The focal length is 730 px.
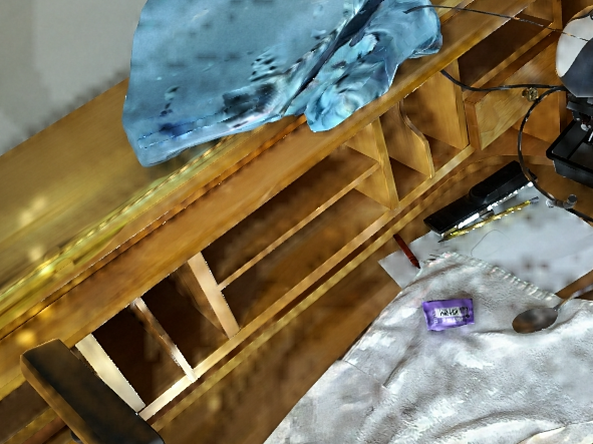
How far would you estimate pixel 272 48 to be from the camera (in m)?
0.71

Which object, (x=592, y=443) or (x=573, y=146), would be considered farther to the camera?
(x=573, y=146)

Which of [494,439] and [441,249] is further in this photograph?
[441,249]

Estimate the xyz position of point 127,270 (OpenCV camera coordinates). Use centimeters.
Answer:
(-16.1, 4.6, 70.6)

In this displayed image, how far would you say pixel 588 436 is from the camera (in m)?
0.83

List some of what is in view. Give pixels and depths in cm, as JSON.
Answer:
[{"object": "purple snack packet", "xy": [460, 310], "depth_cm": 100.6}, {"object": "blue cloth", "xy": [234, 15], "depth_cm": 74.0}, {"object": "silver spoon", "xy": [521, 325], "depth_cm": 96.4}, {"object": "white paper", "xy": [570, 248], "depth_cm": 104.6}, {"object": "black case", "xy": [502, 178], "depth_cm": 115.0}]

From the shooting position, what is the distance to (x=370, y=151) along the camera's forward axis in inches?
36.36

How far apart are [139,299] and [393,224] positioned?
48.2 centimetres

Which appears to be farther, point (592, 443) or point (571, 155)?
point (571, 155)

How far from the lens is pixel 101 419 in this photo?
535 mm

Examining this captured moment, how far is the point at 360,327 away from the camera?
1055 millimetres

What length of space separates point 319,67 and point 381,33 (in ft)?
0.25

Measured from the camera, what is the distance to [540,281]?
1.02m

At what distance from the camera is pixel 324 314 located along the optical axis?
1092 mm

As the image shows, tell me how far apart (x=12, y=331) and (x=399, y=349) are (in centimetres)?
52.2

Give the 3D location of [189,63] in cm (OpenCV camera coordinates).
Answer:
(-10.8, -15.9, 73.3)

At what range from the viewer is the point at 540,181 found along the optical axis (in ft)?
3.82

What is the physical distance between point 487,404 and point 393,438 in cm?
12.4
